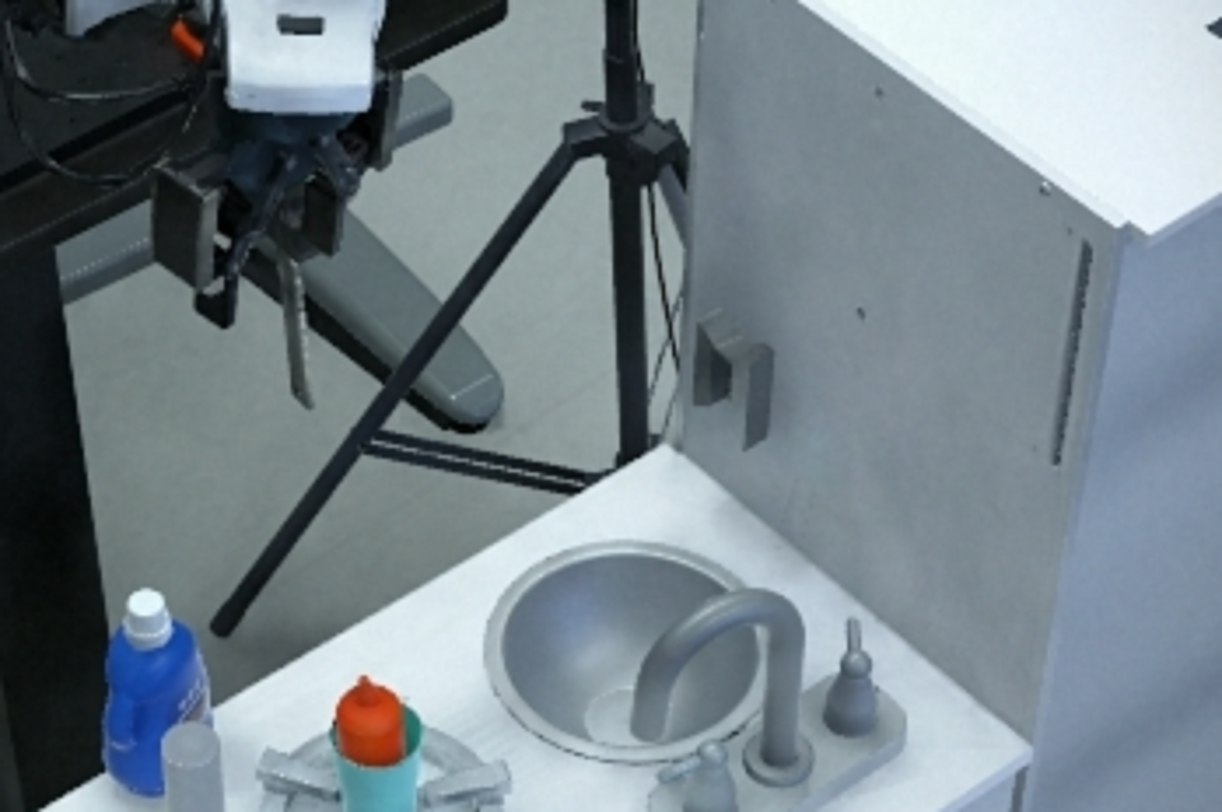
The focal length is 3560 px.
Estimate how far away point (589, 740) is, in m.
1.95
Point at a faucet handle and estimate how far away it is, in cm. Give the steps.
Pixel: (856, 701)
Edges: (850, 616), (850, 738)
Apparent size = 738 - 616 = 122 px
Physical size ≈ 6.6 cm
Distance = focal length * physical size / apparent size = 3560 * 6.6 / 122 = 192.6 cm
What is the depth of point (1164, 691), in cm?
203.6
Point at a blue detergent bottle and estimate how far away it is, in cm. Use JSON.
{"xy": [169, 677], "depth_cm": 187.6}
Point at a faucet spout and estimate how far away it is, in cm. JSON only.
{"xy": [782, 754], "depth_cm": 189.7}
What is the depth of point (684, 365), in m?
2.06
